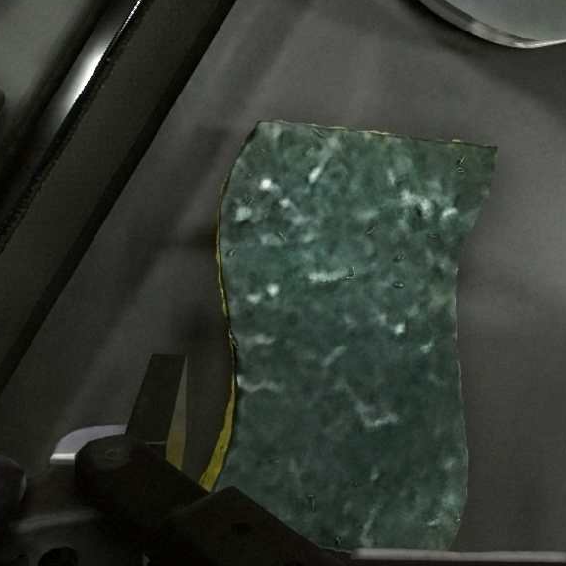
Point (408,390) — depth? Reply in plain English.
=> I'd estimate 19.0cm.
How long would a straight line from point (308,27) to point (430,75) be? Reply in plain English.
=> That's roughly 3.8cm.
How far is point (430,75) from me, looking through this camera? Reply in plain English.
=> Around 21.0cm.
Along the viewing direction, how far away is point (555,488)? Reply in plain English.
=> Roughly 22.1cm.
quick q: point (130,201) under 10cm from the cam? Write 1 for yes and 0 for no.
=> 0
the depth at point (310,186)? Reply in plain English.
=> The camera is 18.1cm from point (310,186).
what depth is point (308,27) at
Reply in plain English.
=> The camera is 20.7cm from point (308,27).
